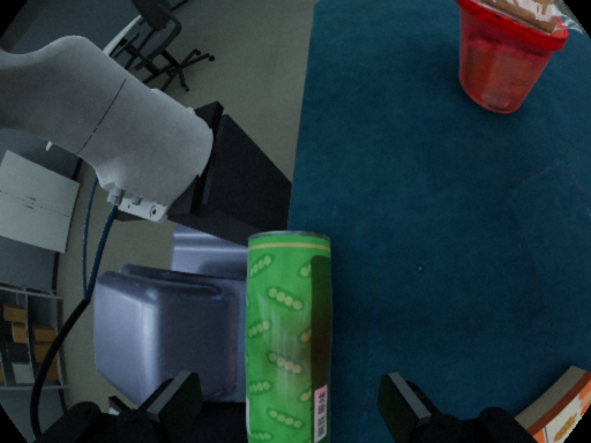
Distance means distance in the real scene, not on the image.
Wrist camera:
The distance separating point (154, 154) and point (181, 137) is roughly 39 mm.
The camera's distance to point (181, 137) is greater than its distance to the red plastic container near (495, 81) by 106 mm.
In camera coordinates, point (395, 366) has a depth of 162 mm.
The estimated distance from point (558, 222) to the red plastic container near (495, 81) is 148 mm.
